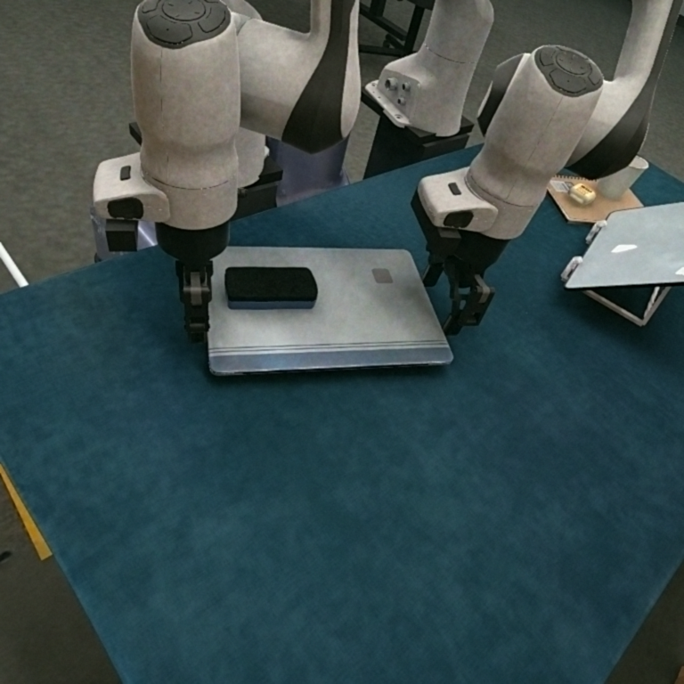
distance camera the white board at pixel (x=645, y=248)
Use mm.
Answer:
In camera coordinates, the white board at pixel (x=645, y=248) has a depth of 828 mm.
How distant is the point at (x=369, y=458) from the point at (x=131, y=180)? Use mm.
Answer:
The distance of the point at (x=131, y=180) from the point at (x=369, y=458) is about 371 mm.
The white stand at pixel (x=618, y=310) is how far from the camera? Use mm.
Answer:
In camera coordinates, the white stand at pixel (x=618, y=310) has a depth of 866 mm.
Which is the more faraway one, the point at (x=131, y=180) or the point at (x=369, y=458)?
Answer:
Seen from the camera, of the point at (x=131, y=180) and the point at (x=369, y=458) the further one is the point at (x=369, y=458).
